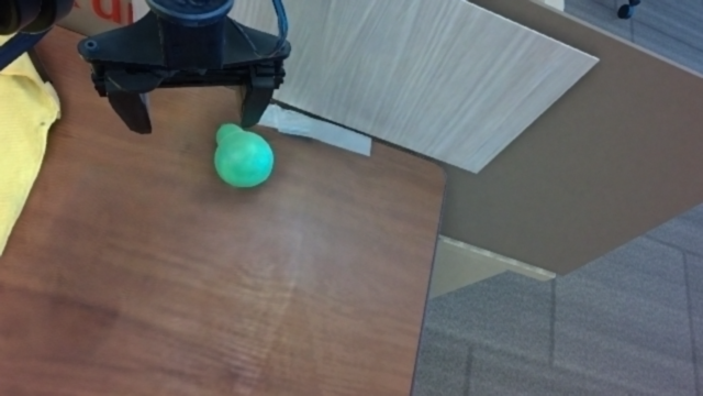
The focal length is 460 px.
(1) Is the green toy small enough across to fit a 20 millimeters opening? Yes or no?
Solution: No
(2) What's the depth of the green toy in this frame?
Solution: Approx. 314 millimeters
